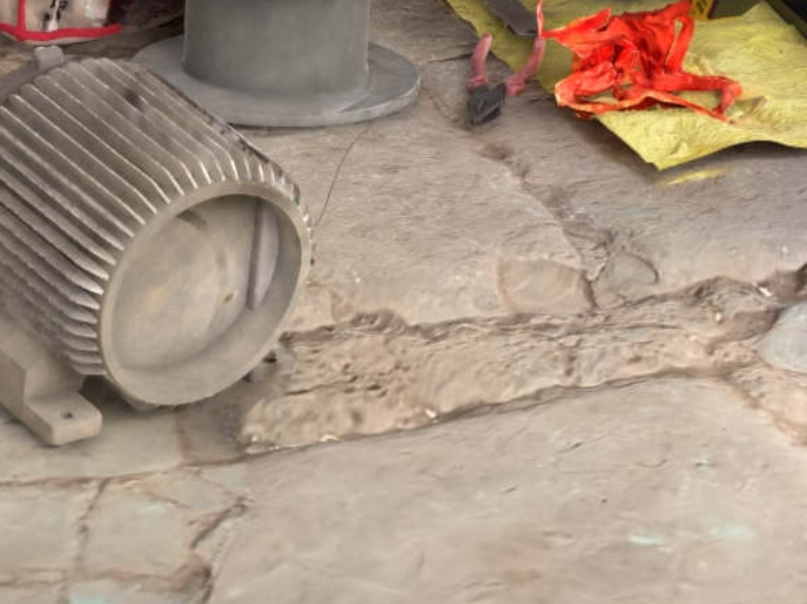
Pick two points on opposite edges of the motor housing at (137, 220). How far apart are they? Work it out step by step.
Real size ~ 25.4 cm
Opposite edges: (137, 65), (137, 409)
Apparent size = 409 - 65 = 344 px
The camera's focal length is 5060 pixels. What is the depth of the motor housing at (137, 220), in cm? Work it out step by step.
Depth = focal length * real size / apparent size = 5060 * 25.4 / 344 = 373.6 cm
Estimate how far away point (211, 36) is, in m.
4.200
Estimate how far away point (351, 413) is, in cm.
364.3
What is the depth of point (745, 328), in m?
3.816
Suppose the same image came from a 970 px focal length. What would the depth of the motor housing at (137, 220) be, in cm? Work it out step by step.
Depth = focal length * real size / apparent size = 970 * 25.4 / 344 = 71.6 cm
